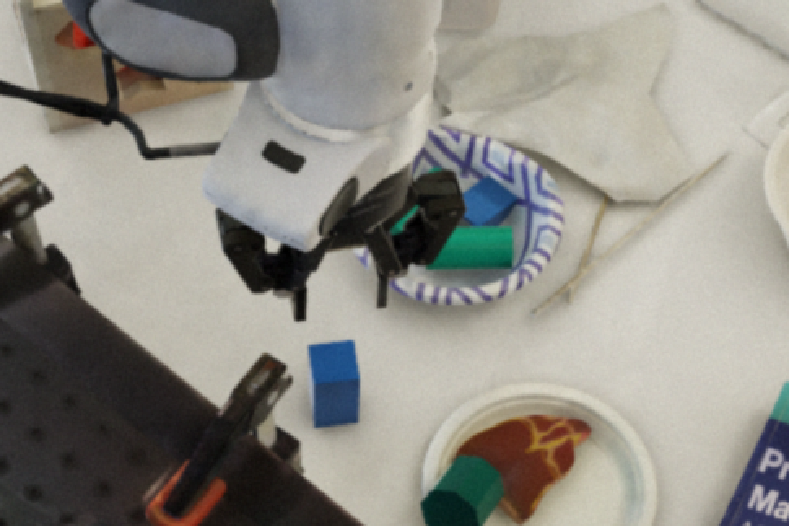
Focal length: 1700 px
is the blue block at (324, 375) thinner than 60 millimeters across
Answer: yes
Which sits closer to the camera, the green block at (479, 479) or the crumpled grey sheet at (553, 92), in this frame?
Answer: green block
